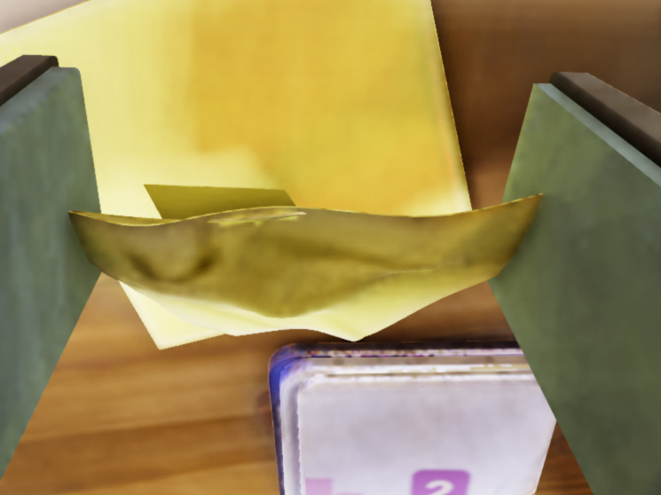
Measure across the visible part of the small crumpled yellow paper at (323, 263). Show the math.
Actual size ~ 5.3 cm
Endpoints: (88, 258), (502, 268)
Size in pixels = sqrt((502 - 88)**2 + (268 - 258)**2) = 414 px
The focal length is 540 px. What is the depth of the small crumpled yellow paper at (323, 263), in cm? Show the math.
Distance = focal length * actual size / size in pixels = 540 * 5.3 / 414 = 6.9 cm
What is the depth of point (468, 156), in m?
0.110
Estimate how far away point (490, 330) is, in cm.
13.2
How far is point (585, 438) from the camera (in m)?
0.051
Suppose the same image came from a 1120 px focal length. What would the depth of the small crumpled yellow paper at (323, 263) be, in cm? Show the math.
Distance = focal length * actual size / size in pixels = 1120 * 5.3 / 414 = 14.3 cm
